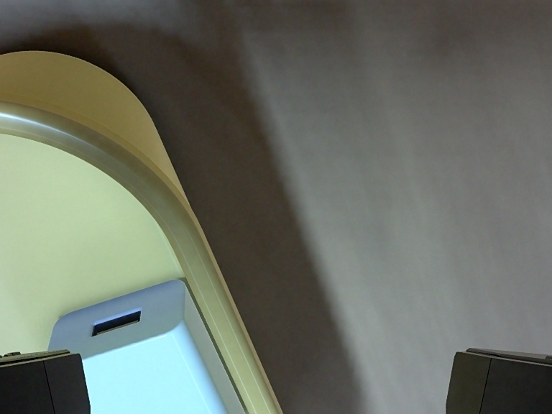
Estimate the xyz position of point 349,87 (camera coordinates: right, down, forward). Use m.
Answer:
(0.017, -0.028, 0.204)

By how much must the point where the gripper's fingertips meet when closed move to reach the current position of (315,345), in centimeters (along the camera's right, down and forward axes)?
(1.2, 2.0, 12.4)

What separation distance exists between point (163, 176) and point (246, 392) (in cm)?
4.5

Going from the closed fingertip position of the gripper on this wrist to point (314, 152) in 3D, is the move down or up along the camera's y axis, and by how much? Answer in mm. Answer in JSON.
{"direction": "up", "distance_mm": 30}

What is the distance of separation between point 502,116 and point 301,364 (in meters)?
0.086

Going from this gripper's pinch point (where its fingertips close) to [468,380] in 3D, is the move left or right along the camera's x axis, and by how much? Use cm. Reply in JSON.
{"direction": "right", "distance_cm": 2.5}

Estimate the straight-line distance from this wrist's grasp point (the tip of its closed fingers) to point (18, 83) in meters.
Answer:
0.075

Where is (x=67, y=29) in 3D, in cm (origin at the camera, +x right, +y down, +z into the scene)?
(-4.6, -3.9, 19.3)

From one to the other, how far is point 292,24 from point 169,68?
2.9 centimetres

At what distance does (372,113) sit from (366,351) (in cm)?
7.1

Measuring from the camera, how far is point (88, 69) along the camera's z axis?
0.186 m

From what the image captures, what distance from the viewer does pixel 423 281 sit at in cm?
23.2

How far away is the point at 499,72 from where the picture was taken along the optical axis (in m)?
0.205

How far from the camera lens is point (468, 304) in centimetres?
23.6

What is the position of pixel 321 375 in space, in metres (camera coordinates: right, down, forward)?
(0.013, 0.047, 0.245)

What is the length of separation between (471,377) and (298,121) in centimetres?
11.0

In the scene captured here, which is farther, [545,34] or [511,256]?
[511,256]

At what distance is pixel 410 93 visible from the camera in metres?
0.206

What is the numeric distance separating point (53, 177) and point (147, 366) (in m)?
0.050

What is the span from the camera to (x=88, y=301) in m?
0.225

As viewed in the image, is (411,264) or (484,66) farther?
(411,264)

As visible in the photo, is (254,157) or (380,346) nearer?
(254,157)

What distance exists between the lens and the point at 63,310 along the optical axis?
22.6 centimetres

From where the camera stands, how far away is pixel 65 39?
0.195 meters

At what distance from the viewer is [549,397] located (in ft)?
0.263
